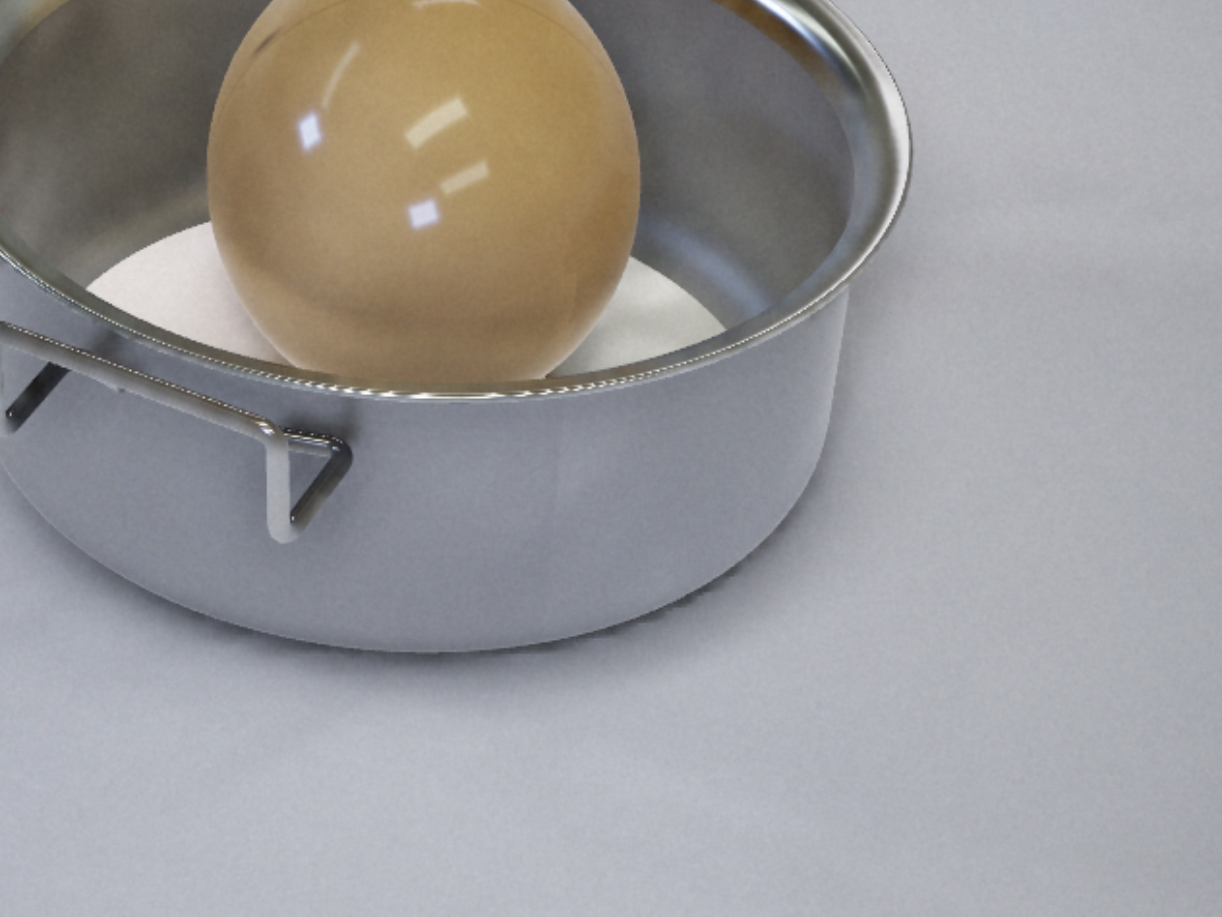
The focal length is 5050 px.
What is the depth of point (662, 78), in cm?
55.3
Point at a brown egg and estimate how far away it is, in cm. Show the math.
Pixel: (470, 213)
Endpoints: (207, 158), (640, 158)
Span in the image = 640 - 207 = 433 px
Actual span: about 4.4 cm
Depth = focal length * actual span / span in the image = 5050 * 4.4 / 433 = 51.3 cm
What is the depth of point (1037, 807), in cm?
48.9
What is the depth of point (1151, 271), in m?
0.566
